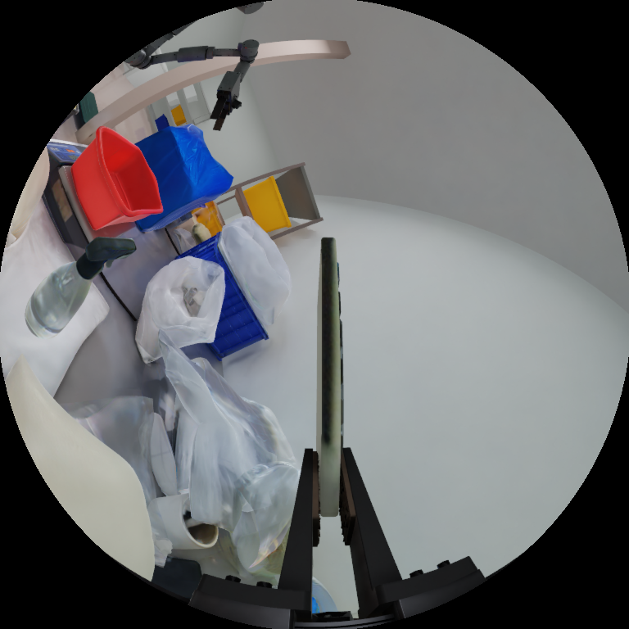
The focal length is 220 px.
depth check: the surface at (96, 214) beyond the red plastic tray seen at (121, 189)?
no

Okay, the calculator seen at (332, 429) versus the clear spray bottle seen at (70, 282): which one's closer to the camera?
calculator

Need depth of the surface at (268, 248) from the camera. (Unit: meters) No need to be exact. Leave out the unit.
1.04

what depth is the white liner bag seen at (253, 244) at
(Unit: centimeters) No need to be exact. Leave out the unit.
74

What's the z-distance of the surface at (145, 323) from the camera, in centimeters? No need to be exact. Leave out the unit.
40

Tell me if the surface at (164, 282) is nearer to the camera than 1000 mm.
yes

